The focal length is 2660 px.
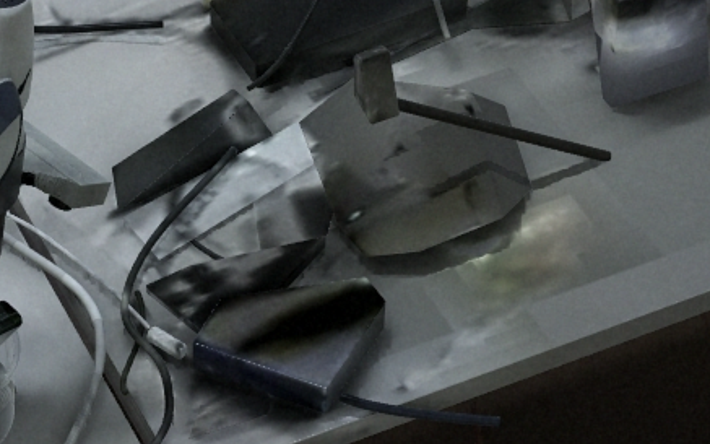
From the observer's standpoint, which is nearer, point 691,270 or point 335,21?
point 691,270

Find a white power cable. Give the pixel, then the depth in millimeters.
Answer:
(80, 423), 2013 millimeters

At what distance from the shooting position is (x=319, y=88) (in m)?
2.297

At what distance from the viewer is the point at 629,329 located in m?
2.114

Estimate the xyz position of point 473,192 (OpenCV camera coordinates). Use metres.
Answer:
(0.096, -0.024, 2.165)

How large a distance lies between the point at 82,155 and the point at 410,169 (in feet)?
0.917

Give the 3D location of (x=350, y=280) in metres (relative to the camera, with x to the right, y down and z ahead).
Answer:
(-0.004, 0.046, 2.092)

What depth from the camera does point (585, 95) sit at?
2.295 m

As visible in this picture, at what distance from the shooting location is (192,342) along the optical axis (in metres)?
2.084

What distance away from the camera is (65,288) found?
213.8 centimetres

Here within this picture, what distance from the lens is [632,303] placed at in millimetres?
2120

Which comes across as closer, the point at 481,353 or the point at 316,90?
the point at 481,353

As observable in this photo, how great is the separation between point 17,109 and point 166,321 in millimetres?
361

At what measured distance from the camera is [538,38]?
7.702ft

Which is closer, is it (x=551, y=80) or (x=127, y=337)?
(x=127, y=337)

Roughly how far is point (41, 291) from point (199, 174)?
182 mm

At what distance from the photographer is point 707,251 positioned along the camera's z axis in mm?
2163

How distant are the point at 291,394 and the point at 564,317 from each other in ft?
0.767
